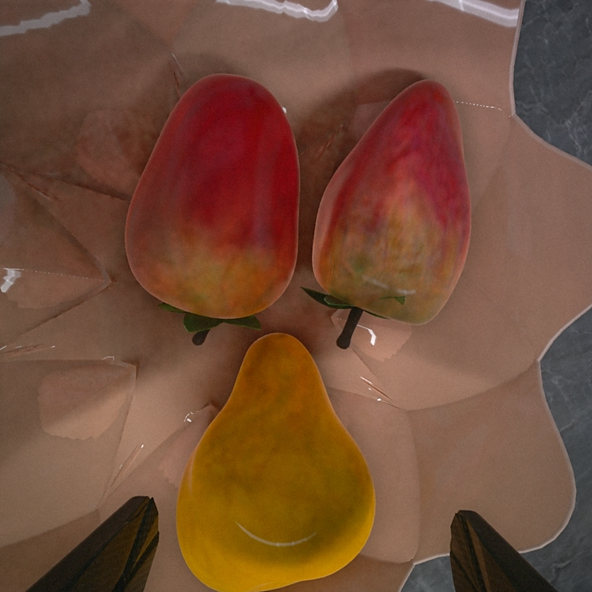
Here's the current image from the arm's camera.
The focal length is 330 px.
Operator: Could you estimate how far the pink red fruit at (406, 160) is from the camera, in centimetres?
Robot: About 8.6 cm.
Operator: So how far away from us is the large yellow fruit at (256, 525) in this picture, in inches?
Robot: I'd say 3.3 in.
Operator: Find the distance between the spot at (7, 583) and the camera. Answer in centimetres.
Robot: Approximately 9.7 cm.
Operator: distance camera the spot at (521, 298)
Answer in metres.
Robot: The camera is 0.121 m from the spot at (521, 298).
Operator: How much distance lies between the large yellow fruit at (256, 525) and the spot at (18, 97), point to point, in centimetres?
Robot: Around 14.1 cm, point to point.
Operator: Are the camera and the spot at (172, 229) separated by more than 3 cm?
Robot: Yes.
